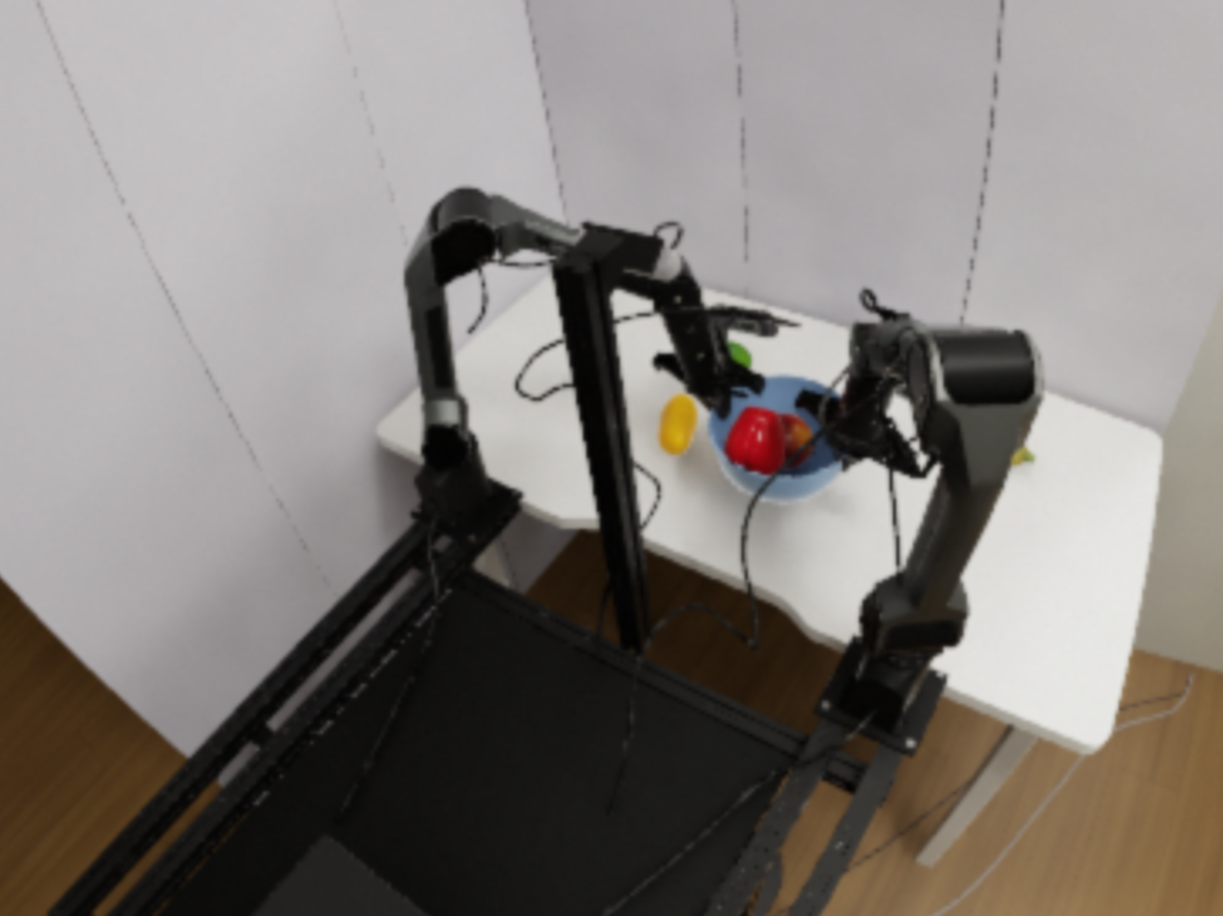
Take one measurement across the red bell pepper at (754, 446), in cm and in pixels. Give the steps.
True size ≈ 8.1 cm
Edge pixels: (754, 407), (754, 471)
Size in pixels = 471 - 407 = 64 px
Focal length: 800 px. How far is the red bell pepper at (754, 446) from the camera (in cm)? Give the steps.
Distance = focal length * true size / size in pixels = 800 * 8.1 / 64 = 101.2 cm
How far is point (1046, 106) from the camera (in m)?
0.863
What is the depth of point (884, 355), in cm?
69.7
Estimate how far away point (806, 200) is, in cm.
122.0
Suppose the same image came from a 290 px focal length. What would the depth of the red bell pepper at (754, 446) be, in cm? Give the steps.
Distance = focal length * true size / size in pixels = 290 * 8.1 / 64 = 36.7 cm
